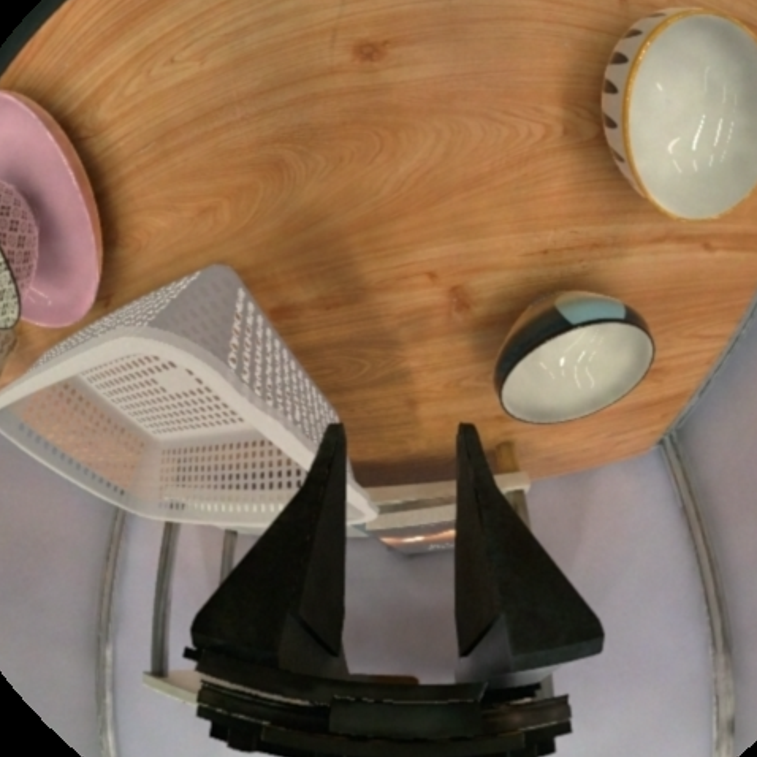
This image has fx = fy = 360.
For alignment with pixel (281,117), the direction of travel is left.
The white plastic bin at (205,331) lies roughly 10.3 cm from the fingertips.
The horizontal offset in the image from the tool tip to the bowl at (602,365) is 15.6 cm to the right.
Right now, the white mug at (10,346) is 43.7 cm from the gripper tips.
I need to move sideways to line up with pixel (599,148), and the move is 10.9 cm to the right.
The approach depth from the fingertips to pixel (281,117) is about 9.8 cm.
